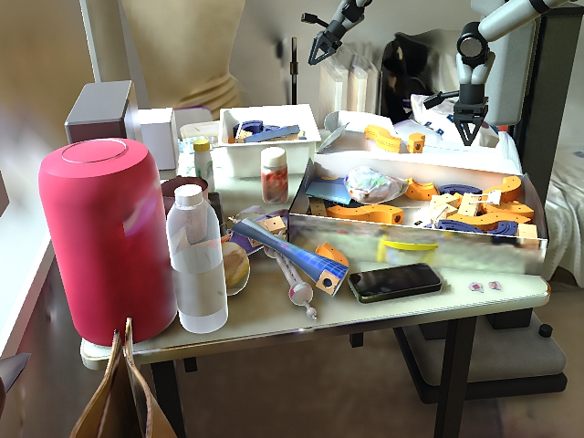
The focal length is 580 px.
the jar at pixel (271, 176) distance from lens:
1382 millimetres
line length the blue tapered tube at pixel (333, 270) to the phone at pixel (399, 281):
135 millimetres
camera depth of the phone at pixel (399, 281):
1095 millimetres
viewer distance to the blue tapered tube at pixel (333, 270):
1055 millimetres
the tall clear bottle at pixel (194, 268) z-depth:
934 millimetres
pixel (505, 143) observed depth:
1557 millimetres
